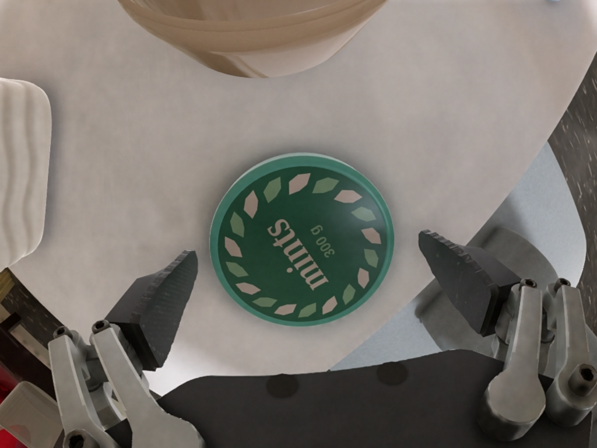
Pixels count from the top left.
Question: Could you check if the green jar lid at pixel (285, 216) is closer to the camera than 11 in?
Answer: yes

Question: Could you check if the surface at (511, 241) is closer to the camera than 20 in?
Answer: yes

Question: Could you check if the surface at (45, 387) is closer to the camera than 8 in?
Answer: no

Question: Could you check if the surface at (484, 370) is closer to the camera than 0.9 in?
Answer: no

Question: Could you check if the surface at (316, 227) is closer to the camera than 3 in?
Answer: no

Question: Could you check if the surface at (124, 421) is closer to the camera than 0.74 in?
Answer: no

